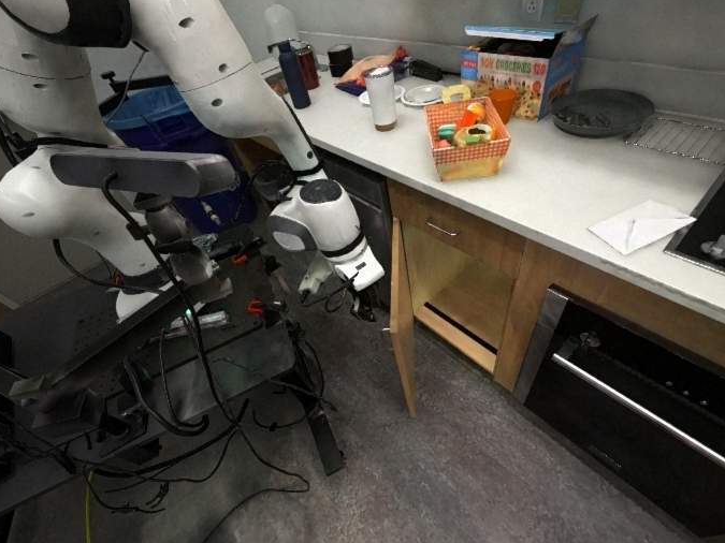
Q: What is the depth value of the dark blue bottle at <298, 97>?
A) 68.2 cm
B) 34.6 cm
C) 134.5 cm
A: C
Q: Compute the depth of the basket at <478, 161> in camera coordinates.
A) 77.9 cm
B) 168.3 cm
A: A
Q: How much distance separates the camera from the oven door at <637, 441>?
A) 76.4 cm
B) 109.4 cm
C) 37.2 cm
D) 53.3 cm
A: A
Q: For this image, determine the depth of the point at <159, 173>.
A) 26.5 cm
B) 14.1 cm
A: A
Q: Tell me which of the point at <609, 165> and the dark gray round dish at <623, 113> is more distant from the lens.
A) the dark gray round dish at <623, 113>
B) the point at <609, 165>
A: A
Q: Estimate the distance from the camera to the cabinet door at <397, 267>.
A) 93.0 cm
B) 184.8 cm
C) 46.8 cm
D) 367.1 cm
A: A
